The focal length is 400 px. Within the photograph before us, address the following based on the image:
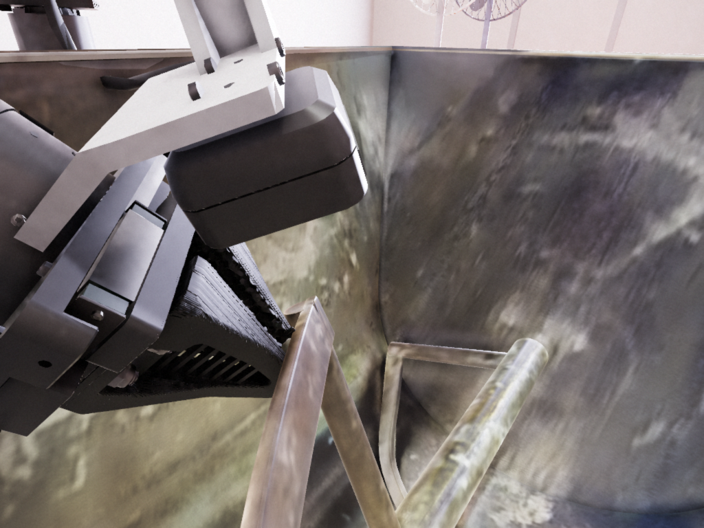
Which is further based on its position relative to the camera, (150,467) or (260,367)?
(150,467)

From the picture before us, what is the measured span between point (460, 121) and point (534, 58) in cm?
7.1

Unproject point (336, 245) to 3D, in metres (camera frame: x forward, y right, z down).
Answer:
(0.396, -0.015, -0.018)

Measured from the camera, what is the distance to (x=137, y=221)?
0.110 m

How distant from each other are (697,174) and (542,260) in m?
0.119

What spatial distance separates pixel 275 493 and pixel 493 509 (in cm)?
42.2

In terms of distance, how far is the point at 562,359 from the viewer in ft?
1.213

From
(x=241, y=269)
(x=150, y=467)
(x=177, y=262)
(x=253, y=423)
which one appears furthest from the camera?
(x=253, y=423)

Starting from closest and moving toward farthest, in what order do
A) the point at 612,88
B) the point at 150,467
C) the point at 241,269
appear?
1. the point at 241,269
2. the point at 612,88
3. the point at 150,467

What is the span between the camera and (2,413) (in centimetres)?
9.3

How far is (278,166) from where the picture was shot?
0.266 ft

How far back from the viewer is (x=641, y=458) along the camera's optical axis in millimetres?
358

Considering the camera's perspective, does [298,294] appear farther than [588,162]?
Yes

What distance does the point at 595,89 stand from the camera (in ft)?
0.915

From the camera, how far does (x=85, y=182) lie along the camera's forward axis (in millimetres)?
79

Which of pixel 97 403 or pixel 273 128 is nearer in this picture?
pixel 273 128

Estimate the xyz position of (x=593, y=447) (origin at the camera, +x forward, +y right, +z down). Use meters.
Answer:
(0.384, 0.232, 0.177)

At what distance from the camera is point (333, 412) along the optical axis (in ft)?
0.656

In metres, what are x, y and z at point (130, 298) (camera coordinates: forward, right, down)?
(0.094, -0.052, 0.008)

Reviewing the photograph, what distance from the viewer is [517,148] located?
32.7 centimetres

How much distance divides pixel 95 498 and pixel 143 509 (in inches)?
1.64

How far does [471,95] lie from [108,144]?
0.319 metres

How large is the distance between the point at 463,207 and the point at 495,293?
90 mm
